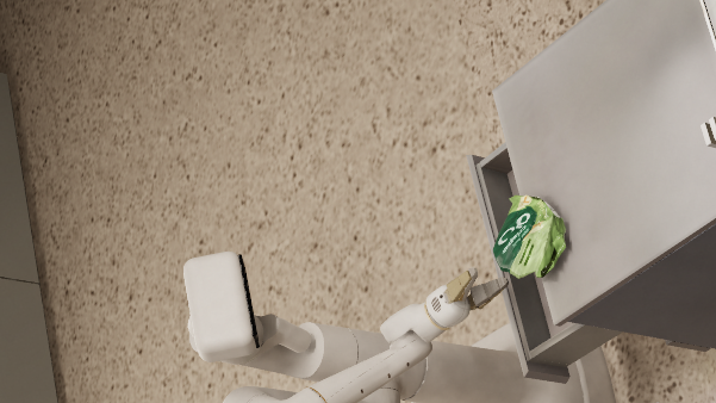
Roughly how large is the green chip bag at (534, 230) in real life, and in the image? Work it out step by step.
Real span: about 17.7 cm
Edge pixels: (518, 278), (545, 201)
Apparent span = sqrt((545 - 518)^2 + (278 - 201)^2) = 82 px
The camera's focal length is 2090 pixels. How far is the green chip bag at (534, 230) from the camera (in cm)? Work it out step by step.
Distance = focal length * real span / apparent span = 2090 * 17.7 / 82 = 451.1 cm
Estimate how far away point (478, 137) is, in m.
5.927
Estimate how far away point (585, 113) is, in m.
4.496
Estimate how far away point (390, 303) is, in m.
6.124
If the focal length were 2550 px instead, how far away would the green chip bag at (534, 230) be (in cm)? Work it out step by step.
Distance = focal length * real span / apparent span = 2550 * 17.7 / 82 = 550.4 cm
